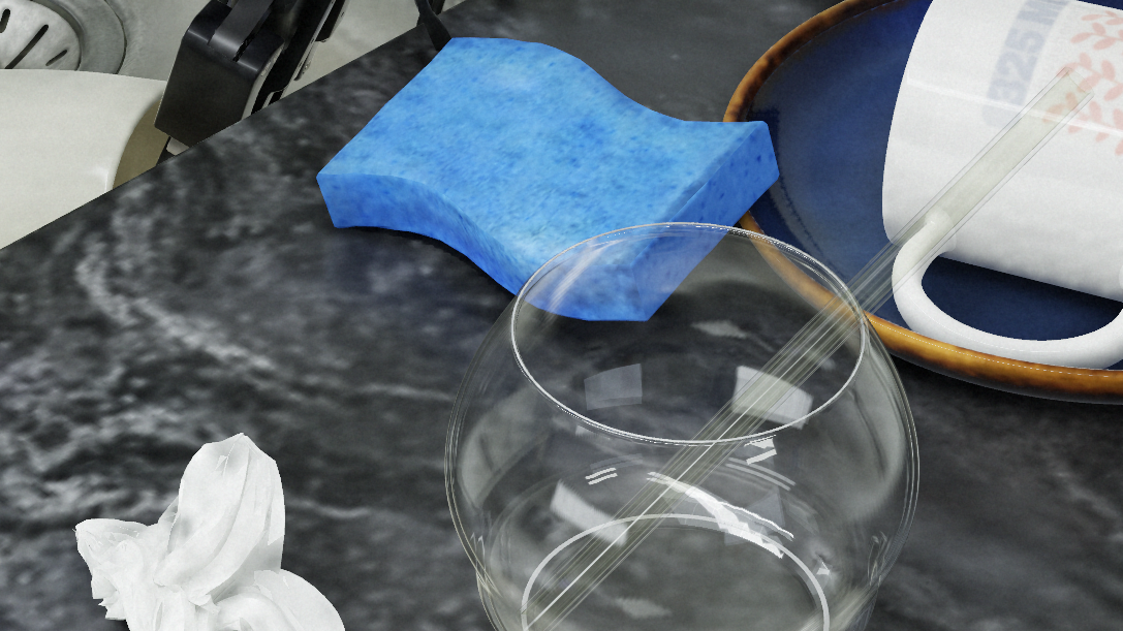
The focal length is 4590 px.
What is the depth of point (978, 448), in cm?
128.2
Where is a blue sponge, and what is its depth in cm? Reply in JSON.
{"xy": [525, 144], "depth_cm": 133.2}
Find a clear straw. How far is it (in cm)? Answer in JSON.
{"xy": [950, 201], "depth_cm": 114.1}
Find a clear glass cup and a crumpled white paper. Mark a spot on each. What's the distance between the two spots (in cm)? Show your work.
Clear glass cup: at (583, 582), depth: about 114.3 cm
Crumpled white paper: at (203, 580), depth: about 119.5 cm
Difference across the image: about 9.8 cm
Depth difference = 119.5 - 114.3 = 5.2 cm
Total distance = sqrt(difference across the image^2 + depth difference^2) = sqrt(9.8^2 + 5.2^2) = 11.1 cm
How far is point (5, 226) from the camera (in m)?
1.494
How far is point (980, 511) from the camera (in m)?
1.261
